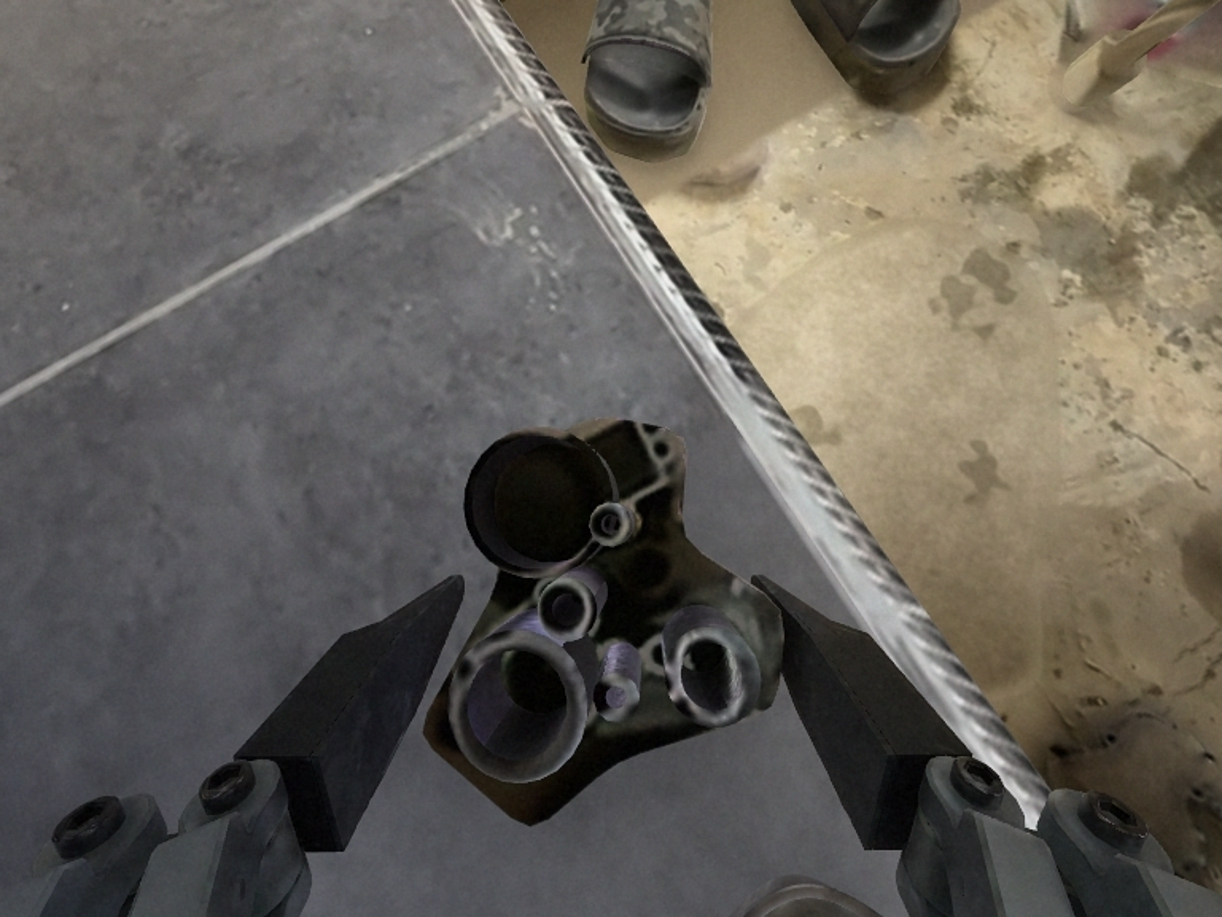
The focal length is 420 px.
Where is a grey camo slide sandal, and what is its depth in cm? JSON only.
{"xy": [651, 39], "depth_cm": 33.6}
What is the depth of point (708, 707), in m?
0.079
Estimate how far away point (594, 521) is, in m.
0.085
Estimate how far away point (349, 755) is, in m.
0.068
